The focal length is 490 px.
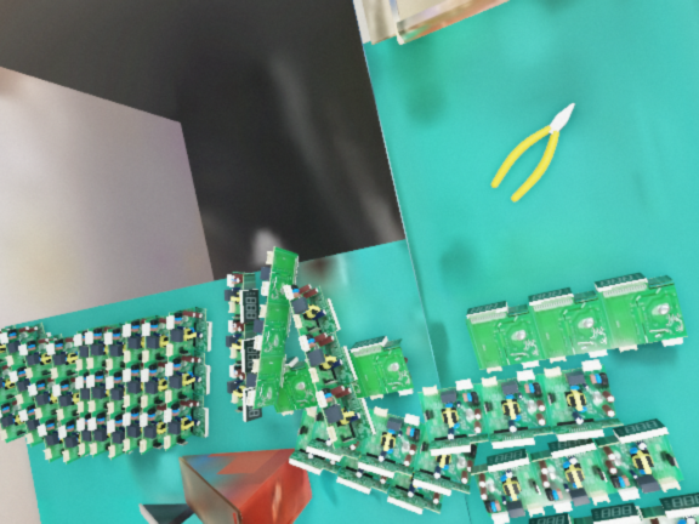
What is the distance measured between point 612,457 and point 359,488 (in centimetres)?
30.2

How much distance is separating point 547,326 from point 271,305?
33.5 centimetres

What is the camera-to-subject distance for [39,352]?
825 millimetres

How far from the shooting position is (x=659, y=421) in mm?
535

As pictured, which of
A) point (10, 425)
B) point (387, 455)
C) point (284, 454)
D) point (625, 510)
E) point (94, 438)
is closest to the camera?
point (625, 510)

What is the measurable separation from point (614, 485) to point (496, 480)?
0.122 metres

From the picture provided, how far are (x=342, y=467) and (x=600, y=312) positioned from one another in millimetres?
386

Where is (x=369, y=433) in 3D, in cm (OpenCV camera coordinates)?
(2.4, 21.1, 60.2)

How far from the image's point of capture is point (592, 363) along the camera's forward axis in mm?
556

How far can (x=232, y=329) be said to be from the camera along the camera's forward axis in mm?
733

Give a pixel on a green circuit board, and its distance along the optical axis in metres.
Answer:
[585, 467], 0.563 metres

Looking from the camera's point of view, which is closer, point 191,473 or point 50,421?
point 191,473

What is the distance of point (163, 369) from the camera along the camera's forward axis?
0.761 meters

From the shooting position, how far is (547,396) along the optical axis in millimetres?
559

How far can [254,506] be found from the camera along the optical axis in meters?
0.583

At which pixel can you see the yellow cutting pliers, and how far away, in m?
(564,117), 0.550 m

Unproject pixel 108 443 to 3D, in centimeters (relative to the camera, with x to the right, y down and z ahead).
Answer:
(-40.5, 30.4, 79.6)

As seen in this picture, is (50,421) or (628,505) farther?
(50,421)

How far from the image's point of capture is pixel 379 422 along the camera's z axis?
25.17 inches
